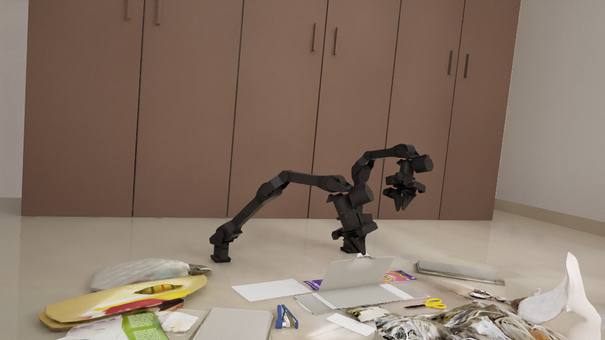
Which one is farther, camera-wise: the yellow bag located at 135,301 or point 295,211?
point 295,211
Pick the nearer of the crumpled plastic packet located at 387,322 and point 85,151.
the crumpled plastic packet located at 387,322
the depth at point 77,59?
about 2.06m
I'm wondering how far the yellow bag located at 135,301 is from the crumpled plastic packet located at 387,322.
about 0.65m
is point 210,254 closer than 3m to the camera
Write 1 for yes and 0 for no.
1
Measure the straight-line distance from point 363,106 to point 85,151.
about 1.59m
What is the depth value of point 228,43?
about 2.32m
